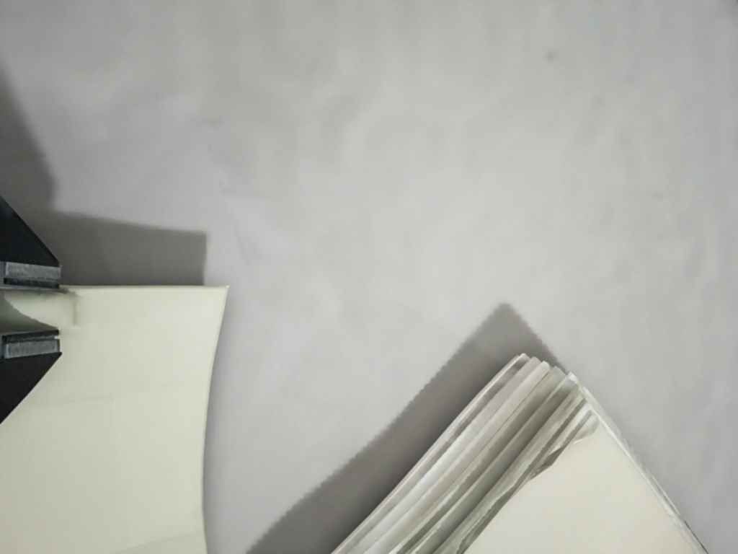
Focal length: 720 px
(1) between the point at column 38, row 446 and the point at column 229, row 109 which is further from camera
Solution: The point at column 229, row 109 lies farther out.
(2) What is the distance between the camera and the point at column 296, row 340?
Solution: It's roughly 0.215 m from the lens.
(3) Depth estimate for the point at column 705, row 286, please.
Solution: The camera is 0.270 m from the point at column 705, row 286.
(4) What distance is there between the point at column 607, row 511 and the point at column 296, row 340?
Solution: approx 0.102 m
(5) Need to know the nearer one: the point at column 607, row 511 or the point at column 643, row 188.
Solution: The point at column 607, row 511 sits closer.
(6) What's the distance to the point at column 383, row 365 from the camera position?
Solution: Maybe 0.224 m.
